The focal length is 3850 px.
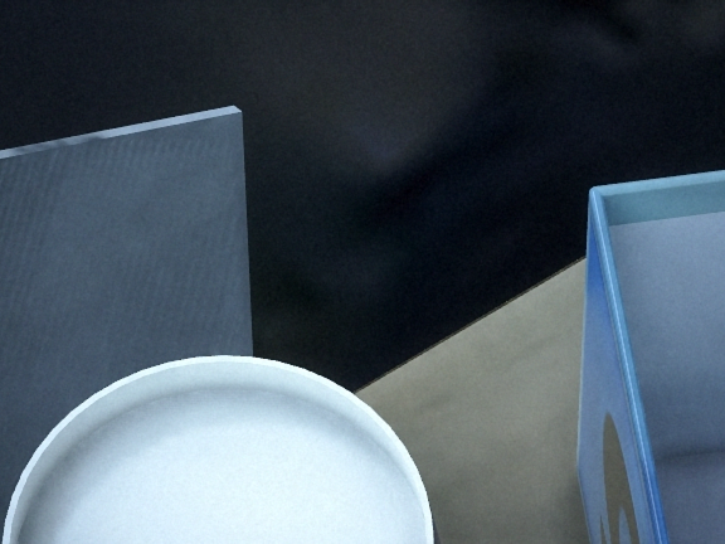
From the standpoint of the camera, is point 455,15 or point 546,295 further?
point 455,15

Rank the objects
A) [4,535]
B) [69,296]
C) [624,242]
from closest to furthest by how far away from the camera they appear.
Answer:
[4,535] → [624,242] → [69,296]

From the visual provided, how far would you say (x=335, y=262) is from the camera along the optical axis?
1.706 metres

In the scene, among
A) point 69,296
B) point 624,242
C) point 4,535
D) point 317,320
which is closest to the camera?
point 4,535

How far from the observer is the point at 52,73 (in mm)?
1760

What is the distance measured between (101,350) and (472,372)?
74.0 cm

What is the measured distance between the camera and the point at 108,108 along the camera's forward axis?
5.741ft

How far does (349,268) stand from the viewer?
1704 mm

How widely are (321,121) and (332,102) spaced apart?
1.1cm

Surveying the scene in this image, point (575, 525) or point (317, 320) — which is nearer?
point (575, 525)

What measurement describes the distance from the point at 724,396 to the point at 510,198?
107.3 cm

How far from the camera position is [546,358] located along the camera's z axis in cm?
67.9

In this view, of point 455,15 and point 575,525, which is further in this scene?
point 455,15

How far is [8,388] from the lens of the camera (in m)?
1.376

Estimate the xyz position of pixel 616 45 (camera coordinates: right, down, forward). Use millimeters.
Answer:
(116, -103, 1760)

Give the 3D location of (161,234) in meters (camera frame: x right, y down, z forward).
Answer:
(-0.072, -0.013, 1.390)

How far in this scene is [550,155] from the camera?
68.15 inches

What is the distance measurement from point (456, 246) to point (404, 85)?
0.290 feet

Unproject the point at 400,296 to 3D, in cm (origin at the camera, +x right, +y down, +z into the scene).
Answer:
(1.7, 1.1, 169.6)

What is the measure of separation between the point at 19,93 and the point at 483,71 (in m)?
0.212

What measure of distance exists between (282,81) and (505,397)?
1087 mm

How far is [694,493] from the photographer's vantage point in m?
0.662

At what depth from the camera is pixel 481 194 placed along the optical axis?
172.2 centimetres
